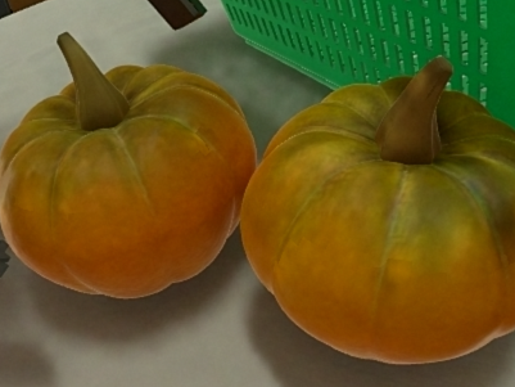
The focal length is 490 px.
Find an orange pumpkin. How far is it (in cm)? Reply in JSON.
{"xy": [76, 215], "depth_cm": 11.2}
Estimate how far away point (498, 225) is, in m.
0.08
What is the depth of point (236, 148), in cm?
12.8
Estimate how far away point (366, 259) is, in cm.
8.7
